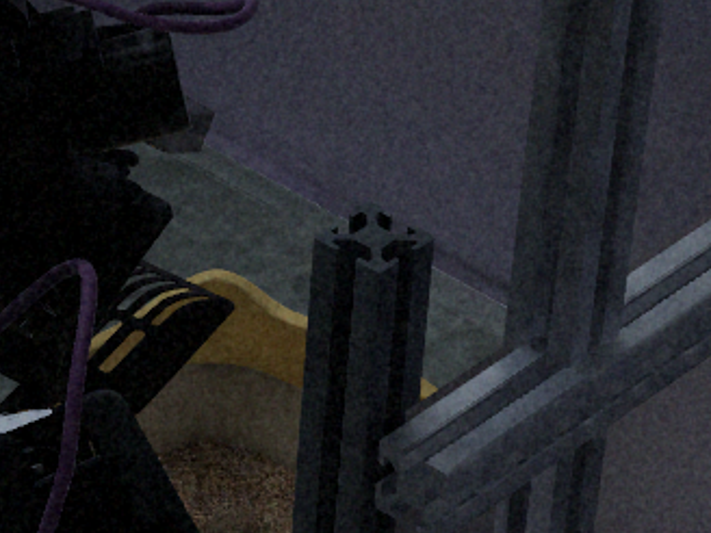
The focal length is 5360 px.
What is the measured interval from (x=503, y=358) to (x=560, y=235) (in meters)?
0.05

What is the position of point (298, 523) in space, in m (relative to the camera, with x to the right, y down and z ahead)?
(-0.020, 0.089, 1.864)

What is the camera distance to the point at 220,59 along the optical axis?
3.48 meters

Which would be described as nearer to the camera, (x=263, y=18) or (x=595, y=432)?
(x=595, y=432)

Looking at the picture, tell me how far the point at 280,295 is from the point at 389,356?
1557 millimetres

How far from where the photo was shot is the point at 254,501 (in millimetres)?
3148

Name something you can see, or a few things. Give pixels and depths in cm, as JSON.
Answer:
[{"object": "black slotted litter scoop", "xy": [159, 345], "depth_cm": 294.7}]

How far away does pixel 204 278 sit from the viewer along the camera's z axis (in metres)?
3.10

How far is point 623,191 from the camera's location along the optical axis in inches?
72.11

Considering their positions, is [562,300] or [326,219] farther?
[326,219]

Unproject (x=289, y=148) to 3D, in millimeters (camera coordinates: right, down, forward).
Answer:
(-43, -76, 3467)

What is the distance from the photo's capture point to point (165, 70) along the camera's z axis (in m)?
2.77

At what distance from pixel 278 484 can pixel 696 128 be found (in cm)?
33.3

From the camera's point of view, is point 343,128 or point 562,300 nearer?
point 562,300

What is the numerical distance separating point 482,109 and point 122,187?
515 millimetres

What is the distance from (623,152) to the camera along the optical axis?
1823mm

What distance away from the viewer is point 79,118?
9.107ft

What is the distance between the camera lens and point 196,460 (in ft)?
10.40
